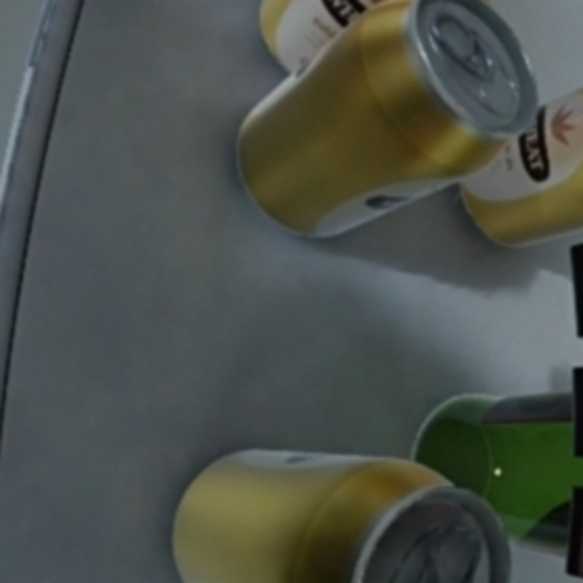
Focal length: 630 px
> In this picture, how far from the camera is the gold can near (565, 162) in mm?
269 mm.
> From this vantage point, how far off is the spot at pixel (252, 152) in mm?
246 mm.
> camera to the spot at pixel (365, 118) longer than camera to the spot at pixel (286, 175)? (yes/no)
No.
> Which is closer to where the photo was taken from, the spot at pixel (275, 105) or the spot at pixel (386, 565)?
The spot at pixel (386, 565).
